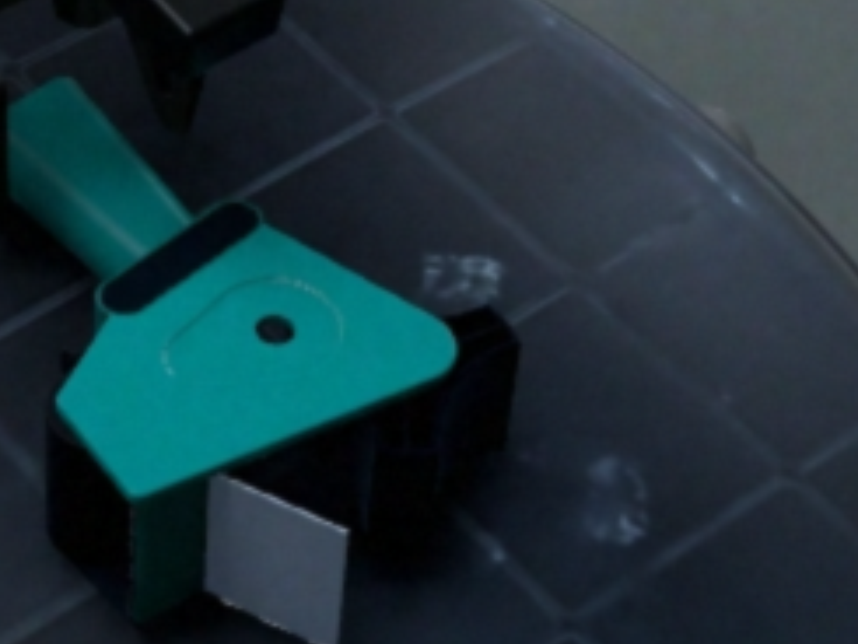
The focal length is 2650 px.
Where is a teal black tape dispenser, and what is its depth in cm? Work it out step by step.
Position in the image: (166, 463)
Opposite edges: (90, 580), (279, 233)
Apparent size = sqrt((279 - 90)^2 + (580 - 233)^2) = 395 px
Physical size: about 12.7 cm
Depth = focal length * physical size / apparent size = 2650 * 12.7 / 395 = 85.2 cm
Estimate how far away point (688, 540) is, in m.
0.864
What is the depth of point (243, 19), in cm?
81.6
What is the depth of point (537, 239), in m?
0.956
